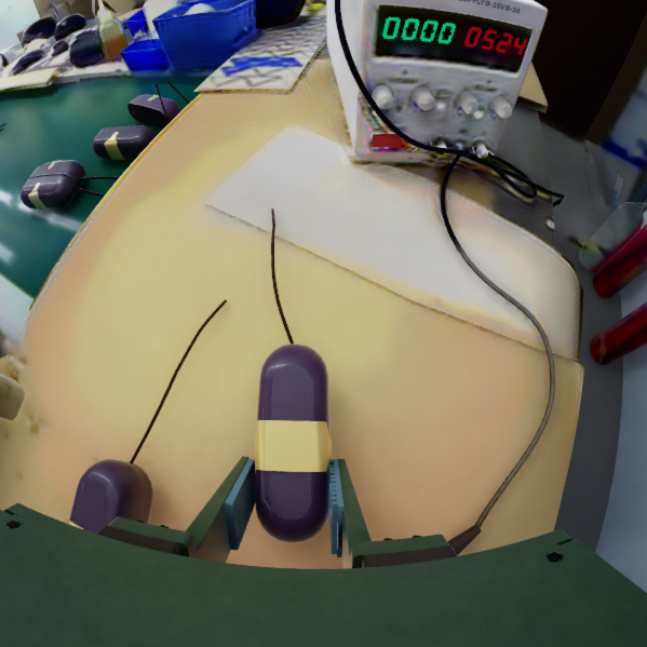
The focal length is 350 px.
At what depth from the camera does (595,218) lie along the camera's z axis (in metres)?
1.315

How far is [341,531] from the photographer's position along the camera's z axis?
113 mm

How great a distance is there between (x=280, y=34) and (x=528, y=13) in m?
0.419

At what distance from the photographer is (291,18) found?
0.425 metres

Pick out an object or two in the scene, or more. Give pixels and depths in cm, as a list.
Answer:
- white sheet (319,198): 26.1 cm
- white bench power supply (402,71): 19.5 cm

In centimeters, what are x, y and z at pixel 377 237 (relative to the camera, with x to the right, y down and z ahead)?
(3.9, -6.2, 24.6)

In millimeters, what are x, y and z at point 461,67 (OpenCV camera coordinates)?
(101, -181, 189)

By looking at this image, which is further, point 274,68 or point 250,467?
point 274,68

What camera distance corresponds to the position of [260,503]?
0.140 metres

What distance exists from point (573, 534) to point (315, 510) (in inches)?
49.05

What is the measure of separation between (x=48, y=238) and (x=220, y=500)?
0.401 metres

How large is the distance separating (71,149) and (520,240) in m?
0.604

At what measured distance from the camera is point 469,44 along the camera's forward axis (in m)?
0.169

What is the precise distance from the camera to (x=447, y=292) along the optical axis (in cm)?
22.8

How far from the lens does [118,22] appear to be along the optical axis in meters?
0.410

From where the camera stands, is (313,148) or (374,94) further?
(313,148)

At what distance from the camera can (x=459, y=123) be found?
23.8cm

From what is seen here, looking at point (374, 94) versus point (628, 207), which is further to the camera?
point (628, 207)
